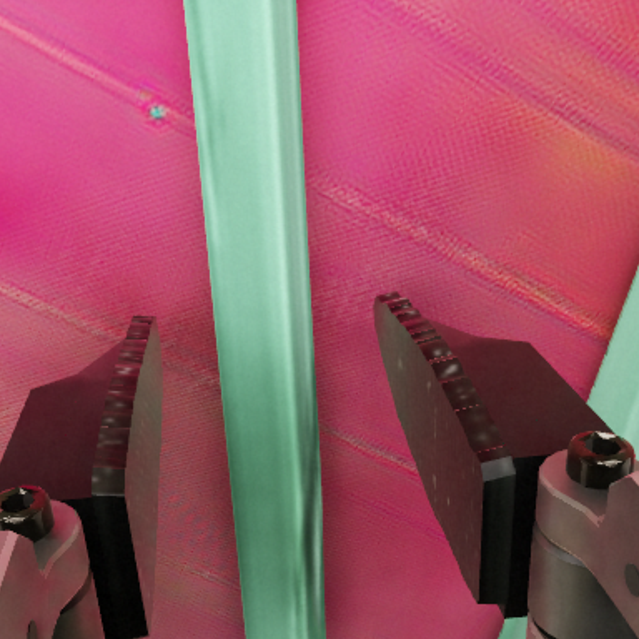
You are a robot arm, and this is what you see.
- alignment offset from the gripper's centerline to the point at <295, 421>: Right 0.006 m, down 0.020 m.
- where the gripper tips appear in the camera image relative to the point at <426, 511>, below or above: Above.
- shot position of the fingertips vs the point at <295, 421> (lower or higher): Higher.
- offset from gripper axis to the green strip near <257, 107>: Left 0.001 m, up 0.036 m.
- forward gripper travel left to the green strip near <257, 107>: 0.005 m.
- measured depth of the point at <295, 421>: 0.150 m.
